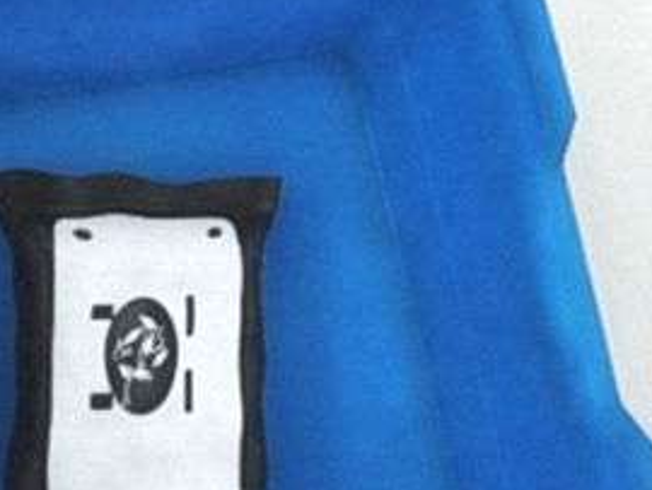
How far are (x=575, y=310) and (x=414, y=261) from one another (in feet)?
0.208

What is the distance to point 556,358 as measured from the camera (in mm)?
249

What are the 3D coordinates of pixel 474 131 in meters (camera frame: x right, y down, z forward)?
(0.044, -0.034, 0.256)

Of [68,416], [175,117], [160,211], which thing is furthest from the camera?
[175,117]

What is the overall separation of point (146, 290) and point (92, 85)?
70mm

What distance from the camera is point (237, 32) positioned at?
0.855 ft

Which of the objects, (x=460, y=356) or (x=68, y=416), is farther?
(x=460, y=356)

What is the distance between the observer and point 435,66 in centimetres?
26.3

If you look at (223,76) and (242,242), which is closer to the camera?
(242,242)

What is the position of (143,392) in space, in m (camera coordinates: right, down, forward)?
(-0.050, 0.040, 0.235)

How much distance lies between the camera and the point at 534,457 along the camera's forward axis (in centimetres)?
26.5

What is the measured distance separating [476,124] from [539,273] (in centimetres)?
4.7

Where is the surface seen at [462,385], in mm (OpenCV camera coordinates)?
(45, 46, 285)

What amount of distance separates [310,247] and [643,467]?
0.119 m

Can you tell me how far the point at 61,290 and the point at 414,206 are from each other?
0.385 feet

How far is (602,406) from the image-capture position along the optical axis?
24.6cm

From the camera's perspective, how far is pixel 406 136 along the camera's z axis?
11.07 inches

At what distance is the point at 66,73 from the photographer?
0.826 feet

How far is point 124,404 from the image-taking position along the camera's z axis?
234mm

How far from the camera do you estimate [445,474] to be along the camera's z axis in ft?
0.982

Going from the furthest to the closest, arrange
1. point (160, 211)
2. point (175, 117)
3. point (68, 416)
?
point (175, 117) > point (160, 211) > point (68, 416)

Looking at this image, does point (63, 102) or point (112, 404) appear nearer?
point (112, 404)

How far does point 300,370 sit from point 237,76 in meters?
0.099
